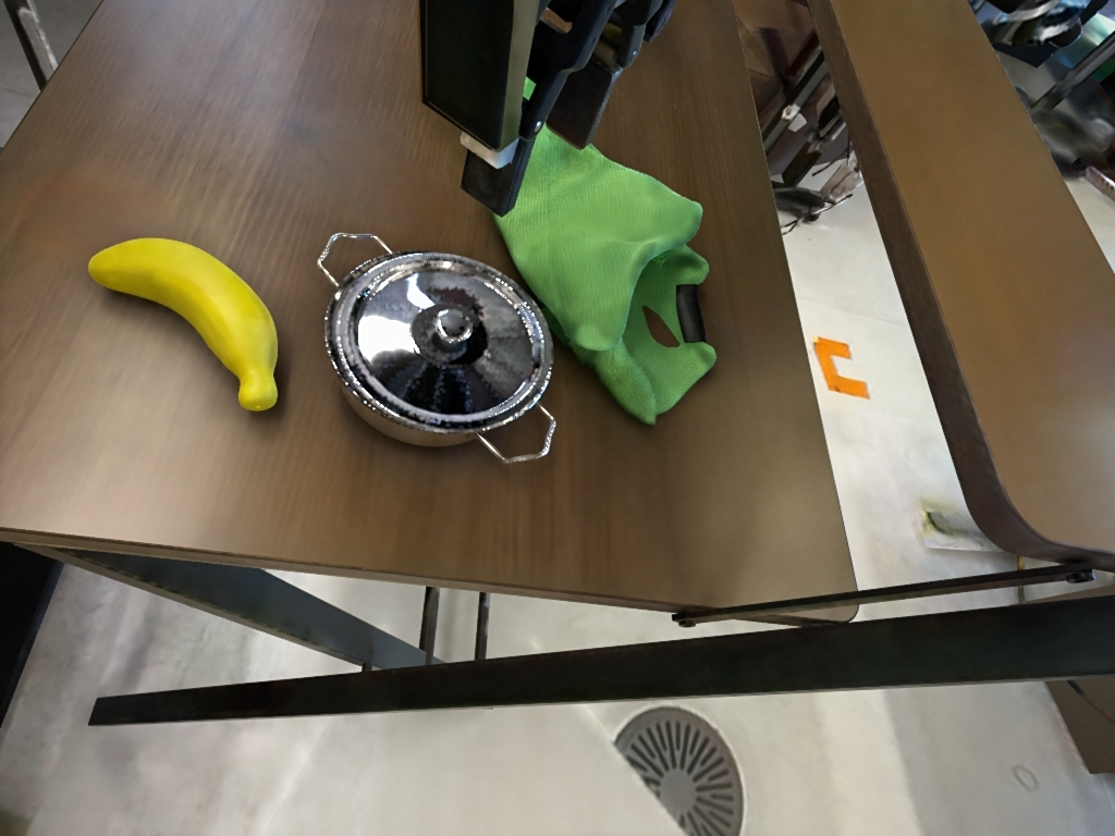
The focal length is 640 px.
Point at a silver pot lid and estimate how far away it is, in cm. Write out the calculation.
Location: (470, 319)
Edges: (338, 308), (549, 378)
Size in the image = √((549 − 338)² + (378 − 308)²) = 222 px
True size ≈ 9.9 cm
Distance from the camera = focal length × true size / size in the image = 640 × 9.9 / 222 = 28.5 cm
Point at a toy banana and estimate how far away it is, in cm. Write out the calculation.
Location: (156, 275)
Edges: (124, 242), (274, 370)
Size in the image = √((274 − 124)² + (370 − 242)²) = 197 px
True size ≈ 8.2 cm
Distance from the camera = focal length × true size / size in the image = 640 × 8.2 / 197 = 26.6 cm
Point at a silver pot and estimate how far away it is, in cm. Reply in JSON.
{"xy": [338, 296], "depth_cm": 28.6}
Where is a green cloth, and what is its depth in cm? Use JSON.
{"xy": [579, 263], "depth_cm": 35.1}
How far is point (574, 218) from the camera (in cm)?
37.5
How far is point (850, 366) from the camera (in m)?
1.535
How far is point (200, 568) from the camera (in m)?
0.336
